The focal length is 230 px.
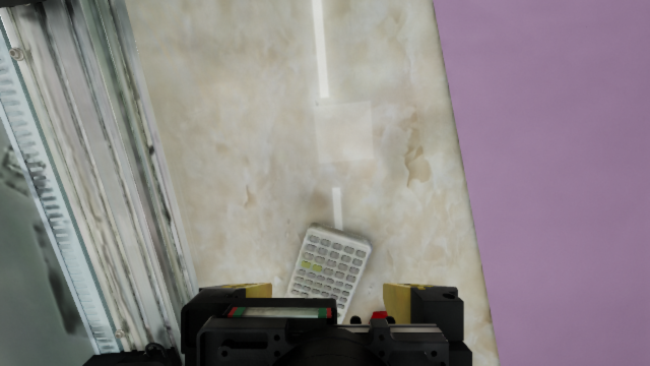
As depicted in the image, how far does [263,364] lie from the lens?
0.307 ft

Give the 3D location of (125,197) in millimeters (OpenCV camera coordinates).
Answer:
(-240, 18, 281)

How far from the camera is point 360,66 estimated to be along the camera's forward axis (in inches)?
9.25

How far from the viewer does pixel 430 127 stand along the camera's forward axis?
0.246m

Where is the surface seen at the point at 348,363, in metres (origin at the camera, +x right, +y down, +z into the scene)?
(0.008, 0.060, 0.078)

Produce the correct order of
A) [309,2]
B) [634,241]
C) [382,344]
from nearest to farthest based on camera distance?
[382,344] → [309,2] → [634,241]

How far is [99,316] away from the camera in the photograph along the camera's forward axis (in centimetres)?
32.1

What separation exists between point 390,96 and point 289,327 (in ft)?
0.730

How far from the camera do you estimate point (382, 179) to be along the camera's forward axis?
260mm

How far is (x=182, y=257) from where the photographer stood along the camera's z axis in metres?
0.319

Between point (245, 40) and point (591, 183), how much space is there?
38.6 cm

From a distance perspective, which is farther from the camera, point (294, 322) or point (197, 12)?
point (197, 12)

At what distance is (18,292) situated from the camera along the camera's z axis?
31.6 cm

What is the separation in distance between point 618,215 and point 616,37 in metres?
0.178

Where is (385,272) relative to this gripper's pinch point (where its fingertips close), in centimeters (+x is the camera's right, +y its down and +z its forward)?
(7.2, 2.3, 9.8)

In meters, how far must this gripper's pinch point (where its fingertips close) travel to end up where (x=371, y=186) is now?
0.122

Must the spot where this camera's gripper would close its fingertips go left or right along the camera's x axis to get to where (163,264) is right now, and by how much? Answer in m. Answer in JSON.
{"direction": "left", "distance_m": 0.212}

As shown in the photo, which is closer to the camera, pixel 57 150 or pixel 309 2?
pixel 309 2

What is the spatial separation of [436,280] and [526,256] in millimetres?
103

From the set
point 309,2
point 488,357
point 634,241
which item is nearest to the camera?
point 309,2

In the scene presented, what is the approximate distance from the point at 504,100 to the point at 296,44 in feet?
0.702

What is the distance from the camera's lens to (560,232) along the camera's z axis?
260mm

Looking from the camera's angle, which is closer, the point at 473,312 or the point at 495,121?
the point at 495,121

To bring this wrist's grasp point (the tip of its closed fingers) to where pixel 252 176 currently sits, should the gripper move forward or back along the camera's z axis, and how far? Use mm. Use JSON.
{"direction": "forward", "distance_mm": 77}

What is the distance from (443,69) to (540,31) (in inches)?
3.45

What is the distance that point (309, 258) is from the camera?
0.271 meters

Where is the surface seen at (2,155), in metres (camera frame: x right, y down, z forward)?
(-0.375, -0.032, 0.272)
